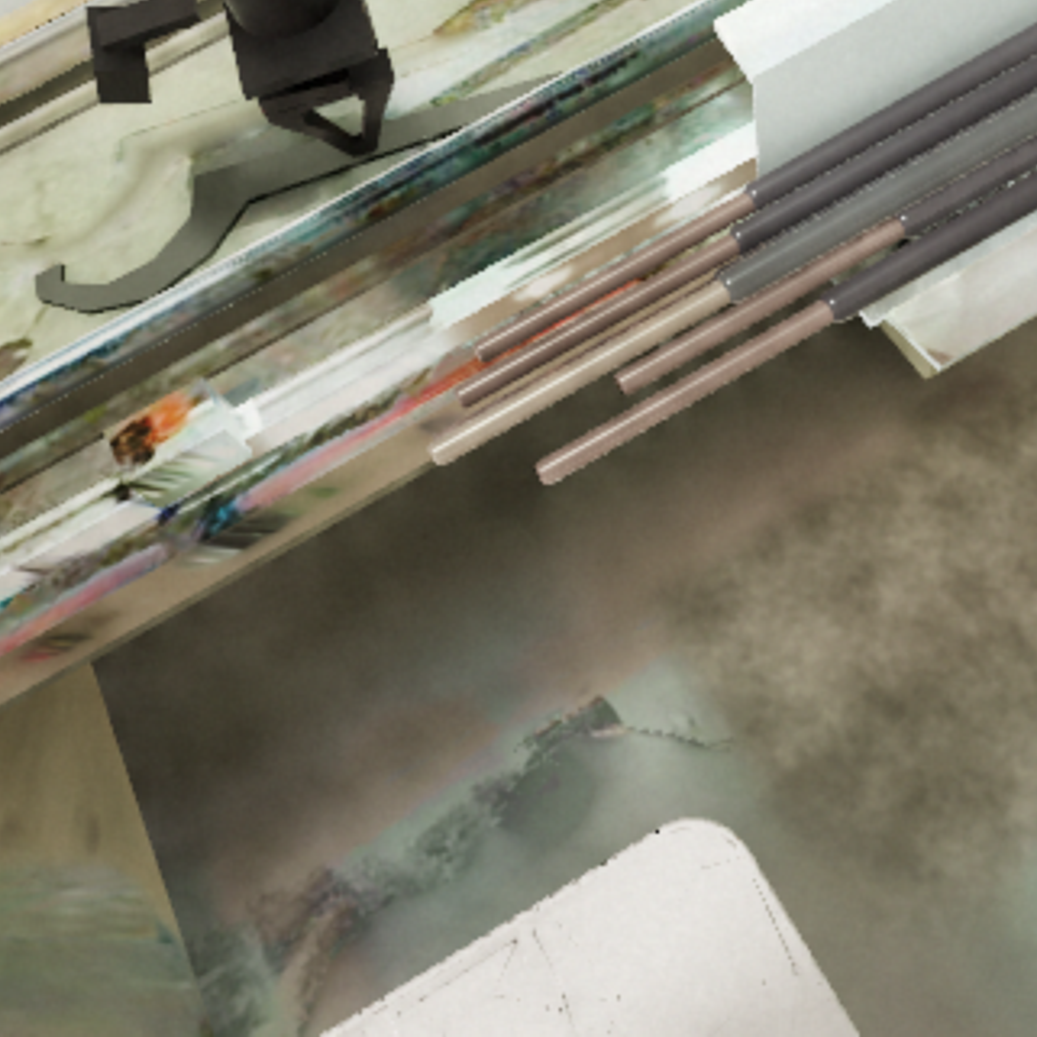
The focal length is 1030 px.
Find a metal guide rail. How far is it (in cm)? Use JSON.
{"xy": [198, 321], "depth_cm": 53.9}
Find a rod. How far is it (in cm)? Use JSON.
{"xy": [838, 305], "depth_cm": 41.3}
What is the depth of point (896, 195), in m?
0.42
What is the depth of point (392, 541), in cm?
124.2
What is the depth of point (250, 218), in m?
0.61
